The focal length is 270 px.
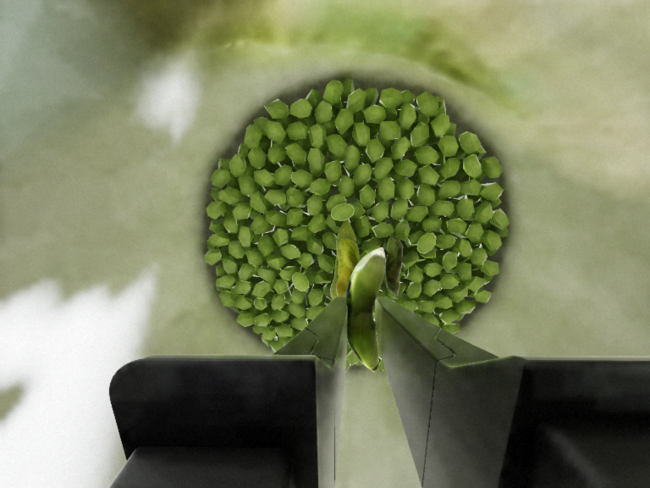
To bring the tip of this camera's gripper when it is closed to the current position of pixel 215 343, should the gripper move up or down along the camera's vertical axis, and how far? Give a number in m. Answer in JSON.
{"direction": "down", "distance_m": 0.035}

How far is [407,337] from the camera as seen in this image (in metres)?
0.07

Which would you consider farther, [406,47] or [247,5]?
[406,47]

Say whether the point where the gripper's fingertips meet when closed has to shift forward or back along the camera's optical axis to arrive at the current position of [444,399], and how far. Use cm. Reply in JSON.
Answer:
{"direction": "back", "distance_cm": 5.6}

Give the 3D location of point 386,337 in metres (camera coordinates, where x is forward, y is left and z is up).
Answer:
(0.089, -0.021, -0.031)

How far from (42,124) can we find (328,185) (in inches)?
4.46

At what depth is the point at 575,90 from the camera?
3.57 inches

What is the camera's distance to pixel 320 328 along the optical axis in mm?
74

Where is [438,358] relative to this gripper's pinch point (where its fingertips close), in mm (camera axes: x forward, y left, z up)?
(-52, -10, 2)

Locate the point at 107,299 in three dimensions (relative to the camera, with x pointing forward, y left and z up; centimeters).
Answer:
(10.9, 9.0, -2.3)

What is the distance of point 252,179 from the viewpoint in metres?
0.16

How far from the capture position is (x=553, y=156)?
118mm

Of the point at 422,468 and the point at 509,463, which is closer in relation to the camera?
the point at 509,463

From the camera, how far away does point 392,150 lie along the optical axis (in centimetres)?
14.9

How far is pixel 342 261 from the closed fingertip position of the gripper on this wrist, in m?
0.04

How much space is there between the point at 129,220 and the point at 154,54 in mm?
68

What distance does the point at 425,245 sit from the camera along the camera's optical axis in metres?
0.15

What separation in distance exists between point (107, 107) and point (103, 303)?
75mm

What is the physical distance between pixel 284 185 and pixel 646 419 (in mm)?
157

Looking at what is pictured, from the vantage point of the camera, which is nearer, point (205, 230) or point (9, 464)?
point (9, 464)

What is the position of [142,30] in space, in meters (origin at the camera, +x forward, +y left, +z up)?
(0.069, 0.048, 0.056)

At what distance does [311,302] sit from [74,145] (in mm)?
133

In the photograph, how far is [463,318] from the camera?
186 millimetres

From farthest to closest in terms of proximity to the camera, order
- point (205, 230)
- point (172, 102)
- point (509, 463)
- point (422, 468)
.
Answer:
point (205, 230)
point (172, 102)
point (422, 468)
point (509, 463)

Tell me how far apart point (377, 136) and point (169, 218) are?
0.12 m

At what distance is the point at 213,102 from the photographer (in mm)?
118

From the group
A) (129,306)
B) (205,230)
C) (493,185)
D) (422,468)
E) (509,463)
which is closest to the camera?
(509,463)
